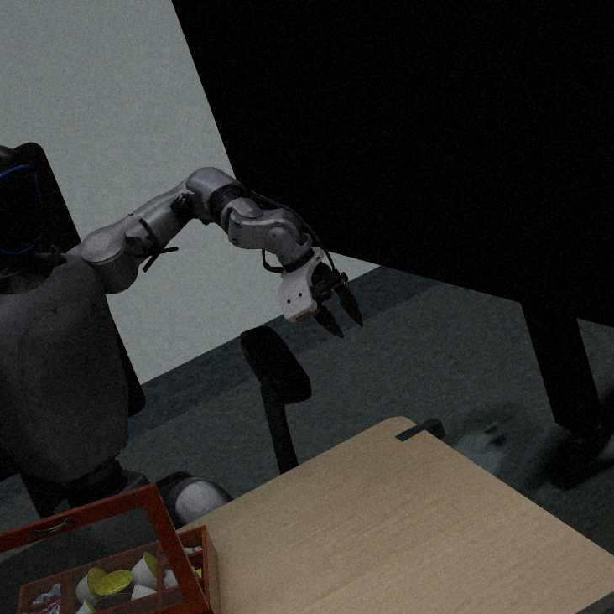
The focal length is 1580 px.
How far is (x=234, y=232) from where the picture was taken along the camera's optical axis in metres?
2.219

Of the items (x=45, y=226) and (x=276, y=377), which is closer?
(x=276, y=377)

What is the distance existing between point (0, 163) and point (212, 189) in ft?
1.077

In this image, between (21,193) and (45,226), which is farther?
(45,226)

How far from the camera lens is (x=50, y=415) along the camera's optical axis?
2191 mm

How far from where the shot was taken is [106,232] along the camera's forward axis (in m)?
2.274

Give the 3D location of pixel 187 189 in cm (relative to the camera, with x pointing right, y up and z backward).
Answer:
(-17.5, 17.2, -232.6)

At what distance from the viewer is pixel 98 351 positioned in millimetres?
2224

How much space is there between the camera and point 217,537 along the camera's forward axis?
2160 millimetres

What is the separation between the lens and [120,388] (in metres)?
2.277

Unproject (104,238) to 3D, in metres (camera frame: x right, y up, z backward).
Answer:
(-0.290, 0.098, -2.266)

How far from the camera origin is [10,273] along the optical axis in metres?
2.178

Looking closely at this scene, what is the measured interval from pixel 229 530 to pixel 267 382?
24.2 centimetres

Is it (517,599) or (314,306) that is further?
(314,306)

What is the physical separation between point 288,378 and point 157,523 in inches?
19.14

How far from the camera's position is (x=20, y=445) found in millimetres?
2208

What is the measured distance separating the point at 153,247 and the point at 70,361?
0.730 ft
